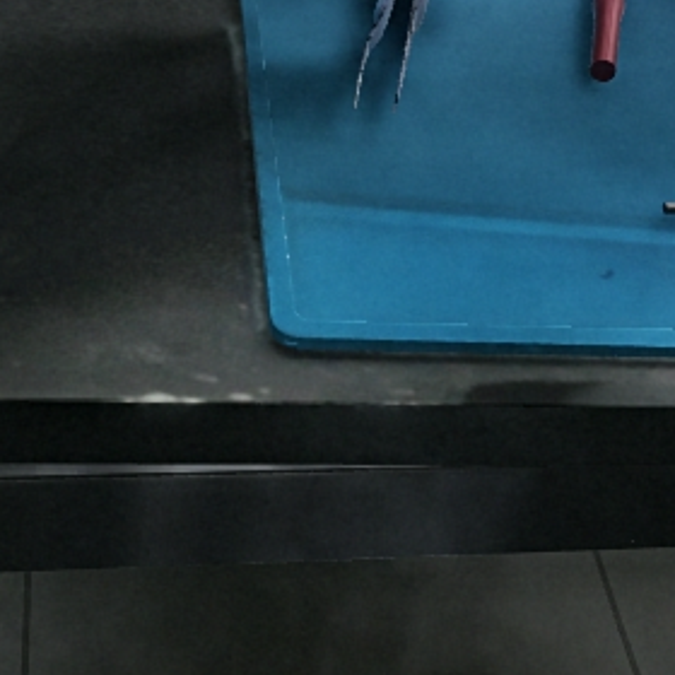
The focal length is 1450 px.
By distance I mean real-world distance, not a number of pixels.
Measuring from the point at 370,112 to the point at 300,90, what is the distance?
0.053ft

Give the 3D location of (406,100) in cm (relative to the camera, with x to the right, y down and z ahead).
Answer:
(1.5, -5.2, 31.3)

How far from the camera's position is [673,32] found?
0.35m

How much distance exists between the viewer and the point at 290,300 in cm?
25.9

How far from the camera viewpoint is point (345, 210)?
28.2 centimetres

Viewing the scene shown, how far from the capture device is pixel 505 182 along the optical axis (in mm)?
296

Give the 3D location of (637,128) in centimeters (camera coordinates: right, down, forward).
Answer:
(6.7, -4.6, 31.7)

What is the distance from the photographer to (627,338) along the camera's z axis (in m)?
0.26

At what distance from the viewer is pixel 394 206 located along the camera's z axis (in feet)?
0.94

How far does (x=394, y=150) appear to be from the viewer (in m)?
0.30

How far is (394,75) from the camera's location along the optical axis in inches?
12.59

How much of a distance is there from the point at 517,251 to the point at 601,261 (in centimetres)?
1.7

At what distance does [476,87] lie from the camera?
0.32 metres

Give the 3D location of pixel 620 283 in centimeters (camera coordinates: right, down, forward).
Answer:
(5.4, -1.1, 27.8)
